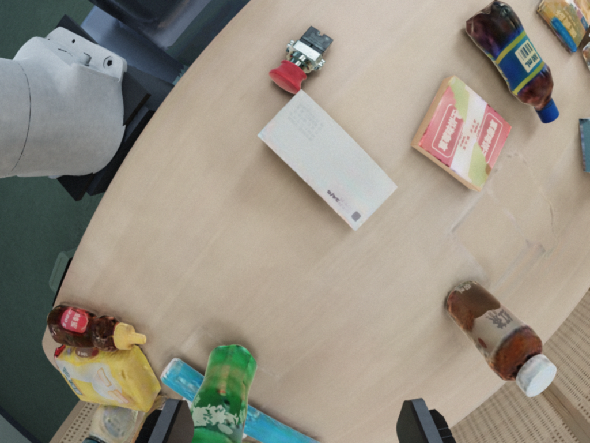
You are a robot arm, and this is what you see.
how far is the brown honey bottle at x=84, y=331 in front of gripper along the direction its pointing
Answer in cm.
20.0cm
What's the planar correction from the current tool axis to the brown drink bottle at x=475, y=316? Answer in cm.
right: 20.5cm and down: 7.6cm
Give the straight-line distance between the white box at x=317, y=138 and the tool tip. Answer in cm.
21.6cm
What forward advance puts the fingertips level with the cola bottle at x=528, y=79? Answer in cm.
19.0cm
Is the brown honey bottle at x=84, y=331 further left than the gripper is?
yes
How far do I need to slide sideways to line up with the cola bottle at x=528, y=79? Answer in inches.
right: 10.2in
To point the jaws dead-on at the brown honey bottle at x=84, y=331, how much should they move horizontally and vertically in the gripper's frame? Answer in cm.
left: 29.1cm and down: 12.9cm
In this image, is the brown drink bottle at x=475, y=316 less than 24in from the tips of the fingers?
yes
